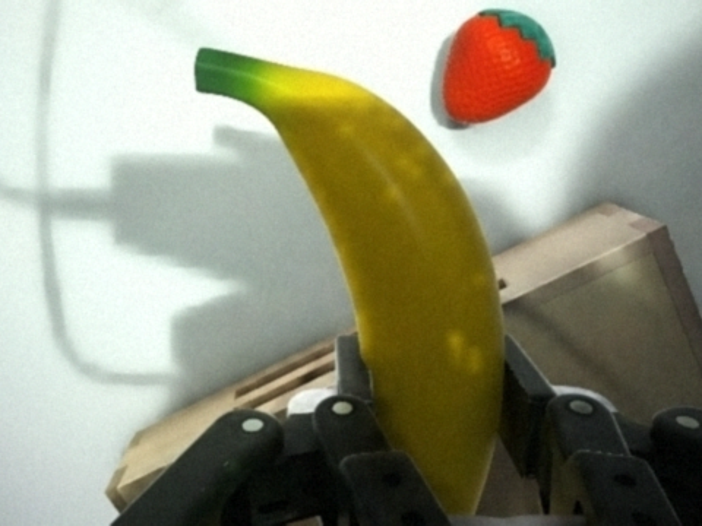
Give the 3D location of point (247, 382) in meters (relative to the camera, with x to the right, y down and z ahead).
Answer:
(-0.056, 0.064, 0.318)

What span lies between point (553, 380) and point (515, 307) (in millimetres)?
41

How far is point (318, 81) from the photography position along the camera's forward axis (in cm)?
13.0

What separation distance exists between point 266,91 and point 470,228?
0.055 meters

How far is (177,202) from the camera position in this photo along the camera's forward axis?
0.295 m

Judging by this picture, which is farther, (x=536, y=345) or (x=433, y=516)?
(x=536, y=345)

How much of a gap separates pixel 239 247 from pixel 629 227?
0.182m

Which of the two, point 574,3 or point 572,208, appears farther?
point 572,208

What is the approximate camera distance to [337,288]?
31.3cm

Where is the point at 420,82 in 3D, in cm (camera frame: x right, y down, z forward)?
(3.3, -8.6, 28.7)

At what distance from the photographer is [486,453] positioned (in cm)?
15.1

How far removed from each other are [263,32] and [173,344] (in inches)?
6.54

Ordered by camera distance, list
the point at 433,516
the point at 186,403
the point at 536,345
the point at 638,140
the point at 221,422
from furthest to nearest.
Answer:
the point at 186,403, the point at 638,140, the point at 536,345, the point at 221,422, the point at 433,516

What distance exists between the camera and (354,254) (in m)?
0.137

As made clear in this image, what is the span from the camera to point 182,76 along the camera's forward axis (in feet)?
0.914

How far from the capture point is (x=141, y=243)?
0.984 ft

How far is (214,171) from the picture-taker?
0.292 metres
